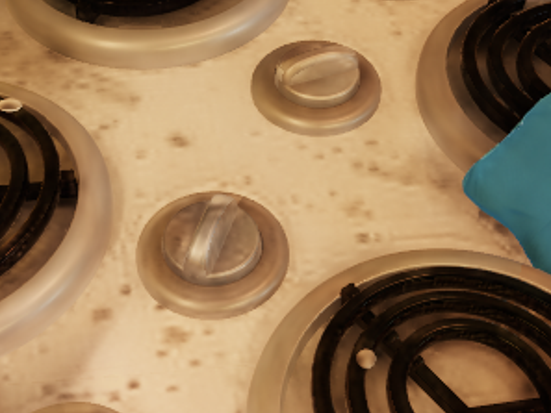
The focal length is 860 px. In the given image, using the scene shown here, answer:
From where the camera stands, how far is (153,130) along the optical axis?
13.55 inches

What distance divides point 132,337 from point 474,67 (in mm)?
172

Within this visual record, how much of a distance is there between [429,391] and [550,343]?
41mm

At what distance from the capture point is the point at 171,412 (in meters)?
0.27

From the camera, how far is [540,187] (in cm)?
30.3

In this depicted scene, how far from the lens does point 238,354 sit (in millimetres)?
280

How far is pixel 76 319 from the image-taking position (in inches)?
11.29

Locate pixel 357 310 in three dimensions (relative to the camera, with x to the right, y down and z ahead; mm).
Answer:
(26, 33, 270)

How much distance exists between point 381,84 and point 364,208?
69mm

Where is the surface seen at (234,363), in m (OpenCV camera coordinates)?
(-0.013, 0.052, 0.277)

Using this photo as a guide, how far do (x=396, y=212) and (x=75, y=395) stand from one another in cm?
13.3

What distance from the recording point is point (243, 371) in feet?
0.91

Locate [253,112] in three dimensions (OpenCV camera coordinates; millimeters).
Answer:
(-9, -38, 352)

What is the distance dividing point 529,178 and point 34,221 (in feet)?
0.56

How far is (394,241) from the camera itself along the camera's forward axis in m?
0.31

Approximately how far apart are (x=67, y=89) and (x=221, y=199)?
102 mm

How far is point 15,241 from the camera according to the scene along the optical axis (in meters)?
0.28

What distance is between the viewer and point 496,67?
0.34 meters
